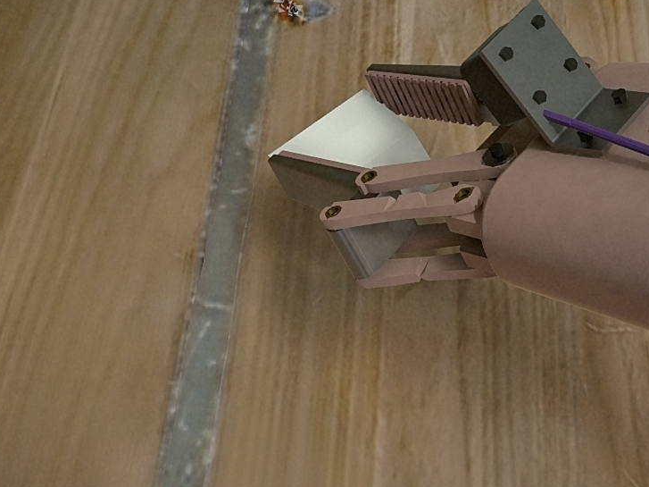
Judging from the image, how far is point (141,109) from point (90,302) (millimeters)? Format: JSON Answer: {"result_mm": 110}
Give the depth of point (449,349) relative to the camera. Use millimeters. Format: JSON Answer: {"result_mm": 427}
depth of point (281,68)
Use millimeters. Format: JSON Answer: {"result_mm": 513}
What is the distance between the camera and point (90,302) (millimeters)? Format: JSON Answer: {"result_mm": 438}
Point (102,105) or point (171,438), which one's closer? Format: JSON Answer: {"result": "point (171,438)"}
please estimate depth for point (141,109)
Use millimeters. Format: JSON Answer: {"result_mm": 497}
